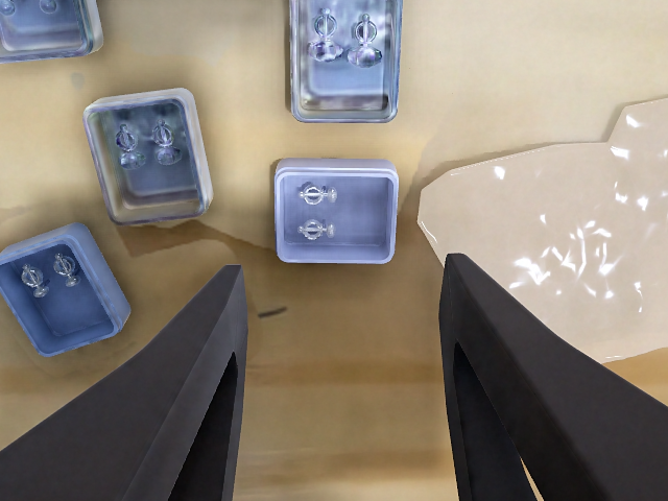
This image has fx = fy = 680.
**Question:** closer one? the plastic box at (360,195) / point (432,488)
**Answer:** The plastic box at (360,195).

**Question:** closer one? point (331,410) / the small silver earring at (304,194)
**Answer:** The small silver earring at (304,194).

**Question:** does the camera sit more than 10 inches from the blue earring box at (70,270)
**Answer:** No.

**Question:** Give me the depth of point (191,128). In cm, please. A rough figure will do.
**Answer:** 13 centimetres.

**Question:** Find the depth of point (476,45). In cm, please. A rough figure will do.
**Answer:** 13 centimetres.

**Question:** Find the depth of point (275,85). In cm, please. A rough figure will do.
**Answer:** 14 centimetres.

